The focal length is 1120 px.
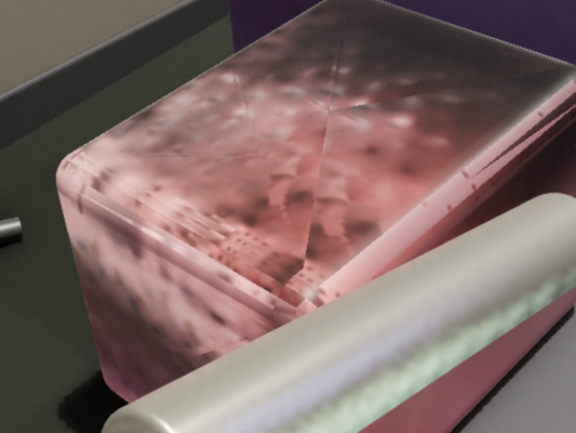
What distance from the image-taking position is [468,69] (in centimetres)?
23.8

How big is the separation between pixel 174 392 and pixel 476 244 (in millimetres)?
62

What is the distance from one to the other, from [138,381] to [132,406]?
0.126 metres

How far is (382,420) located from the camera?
0.218m

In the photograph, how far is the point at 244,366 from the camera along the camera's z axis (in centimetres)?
13.0

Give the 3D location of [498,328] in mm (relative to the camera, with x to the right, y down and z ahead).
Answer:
(30, 16, 165)

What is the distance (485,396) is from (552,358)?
0.020m

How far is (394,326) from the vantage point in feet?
0.480

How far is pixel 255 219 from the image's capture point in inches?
8.04

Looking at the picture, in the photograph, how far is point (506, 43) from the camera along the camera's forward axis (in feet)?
0.805

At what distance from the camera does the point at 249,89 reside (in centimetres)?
23.9

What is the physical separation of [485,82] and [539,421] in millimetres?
75

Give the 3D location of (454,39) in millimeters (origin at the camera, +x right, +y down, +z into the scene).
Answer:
(37, -39, 248)

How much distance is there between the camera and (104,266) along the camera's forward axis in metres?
0.229

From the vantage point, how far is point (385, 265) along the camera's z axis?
197 millimetres

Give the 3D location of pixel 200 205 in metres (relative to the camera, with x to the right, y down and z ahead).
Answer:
(-0.016, -0.002, 0.209)

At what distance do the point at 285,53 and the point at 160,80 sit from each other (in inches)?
6.05

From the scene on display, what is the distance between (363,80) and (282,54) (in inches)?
0.86
